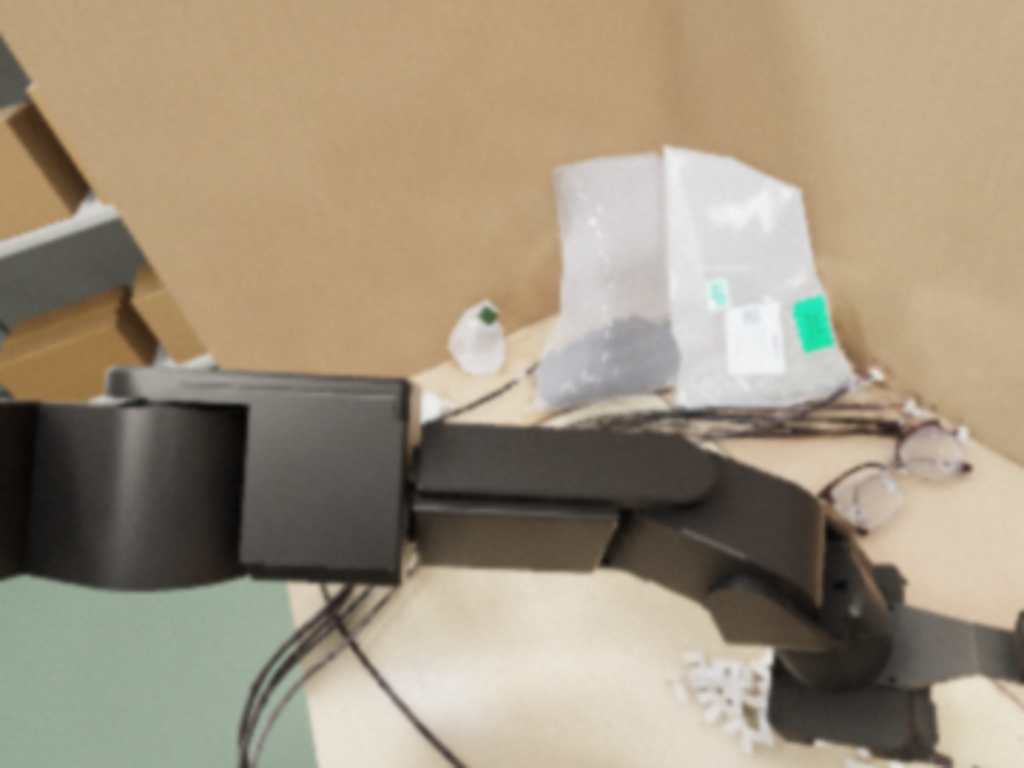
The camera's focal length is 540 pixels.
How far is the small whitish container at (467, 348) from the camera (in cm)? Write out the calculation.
Physical size ~ 8.4 cm
Edge pixels: (470, 310), (483, 375)
Size in pixels = sqrt((483 - 470)**2 + (375 - 310)**2) = 66 px
Distance from the camera = focal length * physical size / size in pixels = 540 * 8.4 / 66 = 68.7 cm
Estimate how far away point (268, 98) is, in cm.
48.9
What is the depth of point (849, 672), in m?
0.276
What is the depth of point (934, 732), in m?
0.271
